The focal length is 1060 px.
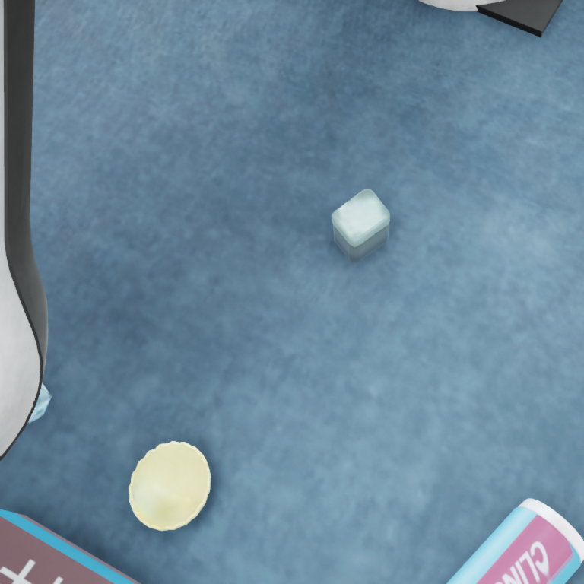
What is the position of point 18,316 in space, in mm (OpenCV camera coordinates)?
(-83, 8, 323)

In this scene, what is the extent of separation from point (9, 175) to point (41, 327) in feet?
0.214

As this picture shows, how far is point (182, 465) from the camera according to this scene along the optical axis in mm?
610

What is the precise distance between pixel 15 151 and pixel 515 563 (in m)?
0.357

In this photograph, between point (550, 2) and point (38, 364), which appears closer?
point (38, 364)

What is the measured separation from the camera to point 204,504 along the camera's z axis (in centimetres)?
58.5

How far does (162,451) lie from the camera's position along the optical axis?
1.975 ft

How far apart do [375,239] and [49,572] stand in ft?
0.895

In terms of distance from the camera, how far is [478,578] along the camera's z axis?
53.9 cm

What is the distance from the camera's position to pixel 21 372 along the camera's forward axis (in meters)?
0.331

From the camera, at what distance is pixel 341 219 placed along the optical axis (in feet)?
2.109

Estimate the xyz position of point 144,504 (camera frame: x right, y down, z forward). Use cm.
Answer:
(-8.4, 12.0, 59.8)

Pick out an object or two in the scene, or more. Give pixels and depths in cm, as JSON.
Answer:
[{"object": "small rounded box", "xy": [362, 234], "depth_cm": 63.8}, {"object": "yellow jagged-rim small cup", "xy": [157, 480], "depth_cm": 60.8}]

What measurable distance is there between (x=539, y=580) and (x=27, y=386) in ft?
1.024

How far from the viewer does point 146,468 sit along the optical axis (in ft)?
1.974

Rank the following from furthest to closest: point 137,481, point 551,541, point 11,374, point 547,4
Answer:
point 547,4, point 137,481, point 551,541, point 11,374

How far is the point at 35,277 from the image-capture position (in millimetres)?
334

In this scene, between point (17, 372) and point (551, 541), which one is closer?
point (17, 372)
